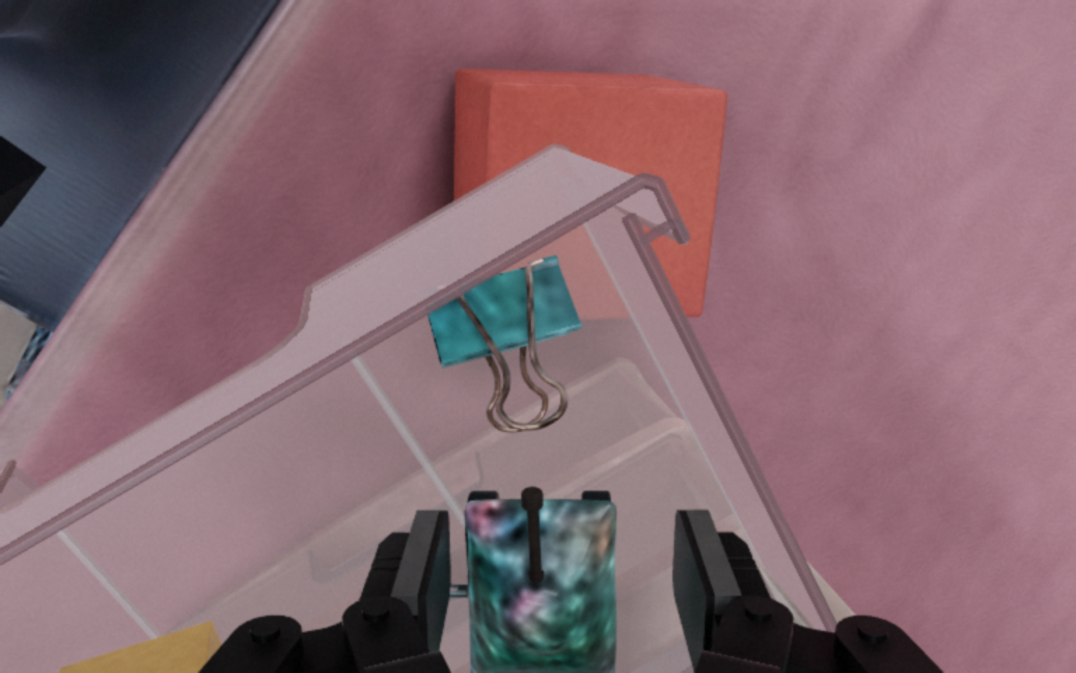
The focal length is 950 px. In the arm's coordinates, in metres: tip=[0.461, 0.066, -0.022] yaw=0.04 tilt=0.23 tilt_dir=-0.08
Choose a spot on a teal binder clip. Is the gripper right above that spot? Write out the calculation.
Teal binder clip: at (493, 306)
Going straight down, the gripper lands at: (554, 538)
Error right in the picture ~ -0.011 m
Error up in the picture ~ 0.053 m
Picture right, in the arm's axes = (cos(yaw), sin(yaw)) = (cos(0.04), sin(0.04)) = (0.999, 0.040)
Picture up, in the arm's axes = (-sin(yaw), cos(yaw)) = (-0.040, 0.999)
Move = error right * picture right + error up * picture up = -0.011 * (0.999, 0.040) + 0.053 * (-0.040, 0.999) = (-0.013, 0.053) m
Goal = tip + move = (0.461, 0.066) + (-0.013, 0.053) = (0.448, 0.119) m
Distance to move = sqrt((-0.013)**2 + 0.053**2) = 0.055 m
Lined up (within 0.02 m)? 0.055 >= 0.02, so no
